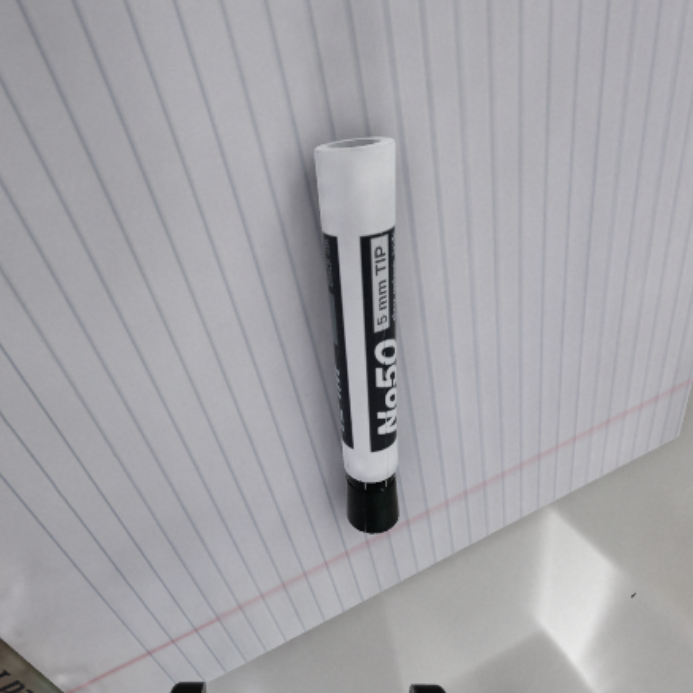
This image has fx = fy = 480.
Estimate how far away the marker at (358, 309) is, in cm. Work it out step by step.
Real span ≈ 1.6 cm
Edges: (329, 309), (396, 309)
Span in pixels = 396 - 329 = 67 px
Depth = focal length × real span / span in pixels = 480 × 1.6 / 67 = 11.5 cm
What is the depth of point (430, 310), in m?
0.143
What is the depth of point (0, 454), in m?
0.118
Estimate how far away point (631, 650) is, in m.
0.365
